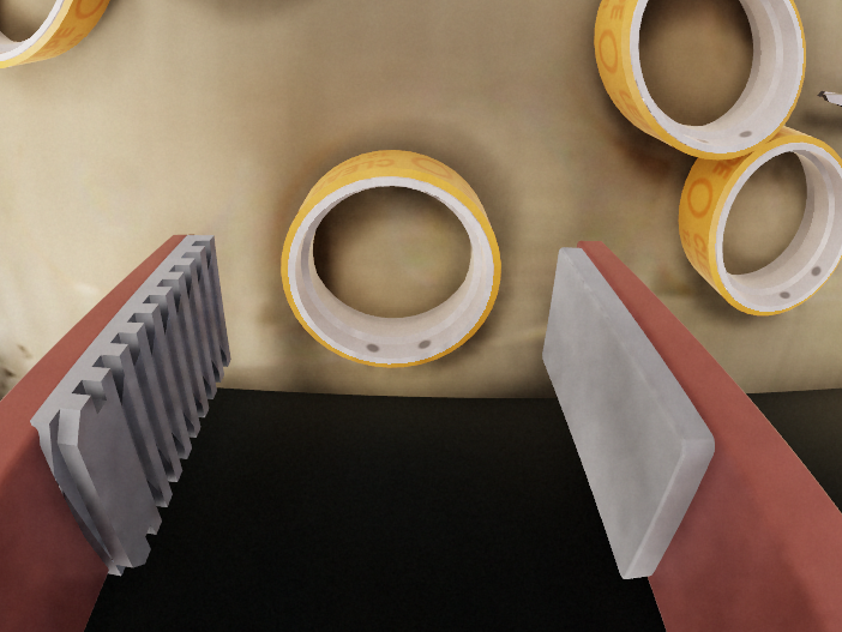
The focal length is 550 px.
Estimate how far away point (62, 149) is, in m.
0.09
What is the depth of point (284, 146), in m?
0.09
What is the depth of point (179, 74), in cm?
8.3
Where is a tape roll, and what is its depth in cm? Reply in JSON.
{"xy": [314, 306], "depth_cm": 9.2}
